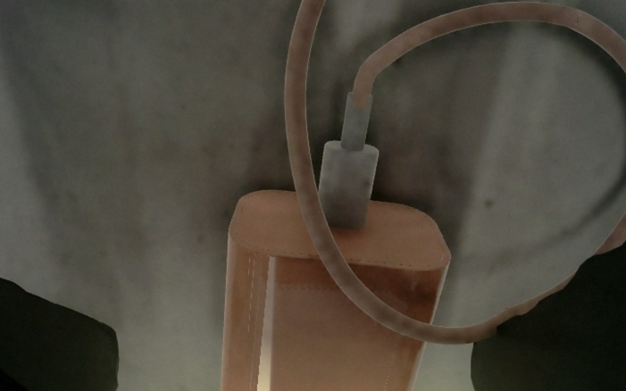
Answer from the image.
Along the camera's viewing axis, the spot at pixel (x=242, y=378) is 9.3 cm out.
In this image, the depth of the pink cable near (x=301, y=162) is roughly 6.8 cm.
Looking through the camera, the spot at pixel (x=588, y=93) is about 9.5 cm away.
The image puts the spot at pixel (x=397, y=134) at a depth of 9.9 cm.
